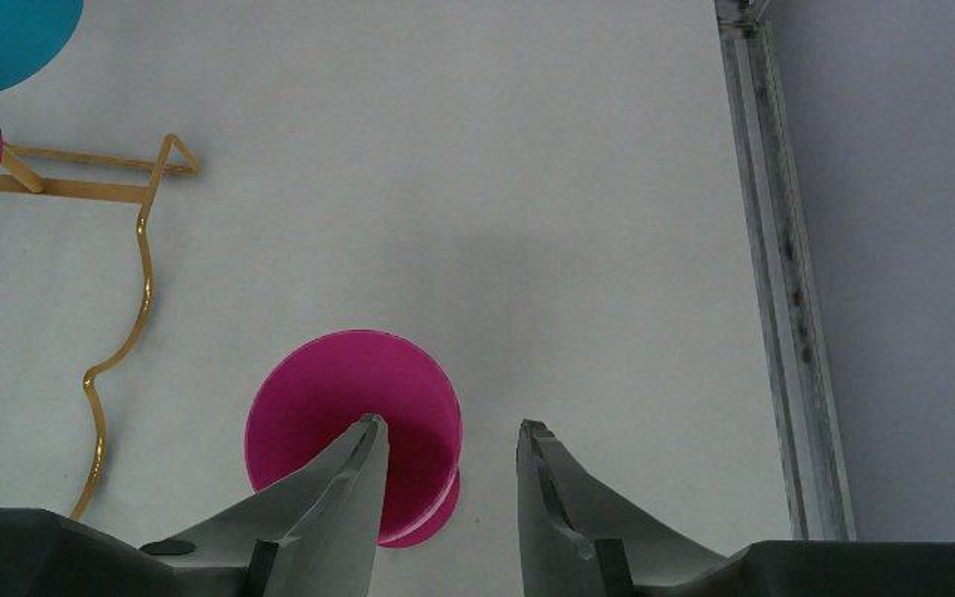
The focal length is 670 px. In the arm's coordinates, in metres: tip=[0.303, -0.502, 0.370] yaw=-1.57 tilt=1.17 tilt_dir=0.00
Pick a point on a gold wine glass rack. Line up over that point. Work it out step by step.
Gold wine glass rack: pixel (26, 181)
Spot straight below the gripper: (466, 514)
Offset right in the image ≈ -0.279 m
Offset up in the image ≈ 0.190 m
Image right, in the arm's axes = (cos(yaw), sin(yaw)) = (cos(-1.57), sin(-1.57)) = (0.001, -1.000)
Image up, in the arm's axes = (-sin(yaw), cos(yaw)) = (1.000, 0.001)
Move = offset right × image right + offset up × image up = -0.279 × (0.001, -1.000) + 0.190 × (1.000, 0.001) = (0.190, 0.279) m
Target = tip + move = (0.303, -0.502) + (0.190, 0.279) = (0.493, -0.223) m
Length of the move = √(0.190² + 0.279²) = 0.338 m
Lined up to begin with (within 0.02 m)? 0.338 ≥ 0.02, so no
